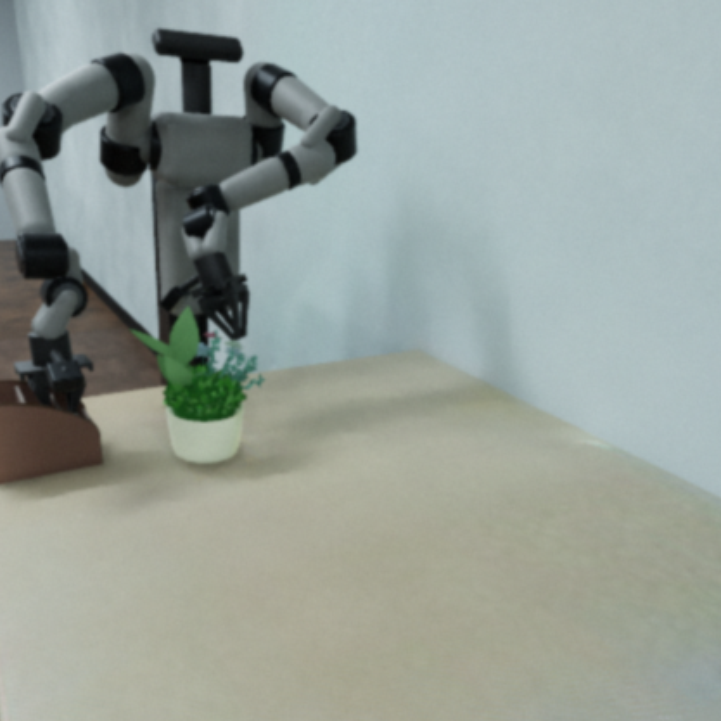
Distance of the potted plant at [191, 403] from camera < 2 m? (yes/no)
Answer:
yes
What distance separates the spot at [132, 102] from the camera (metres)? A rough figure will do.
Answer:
That's 1.22 m.
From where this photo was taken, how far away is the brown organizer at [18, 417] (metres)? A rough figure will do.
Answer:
Approximately 0.87 m.
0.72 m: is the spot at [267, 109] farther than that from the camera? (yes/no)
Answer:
yes
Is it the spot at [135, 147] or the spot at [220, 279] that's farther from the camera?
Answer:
The spot at [135, 147], by depth.
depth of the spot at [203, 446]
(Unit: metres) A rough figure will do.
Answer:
0.97 m, roughly.
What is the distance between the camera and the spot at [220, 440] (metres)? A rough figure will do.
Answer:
About 0.98 m from the camera.
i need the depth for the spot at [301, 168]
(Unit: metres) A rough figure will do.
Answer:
1.19 m, roughly.
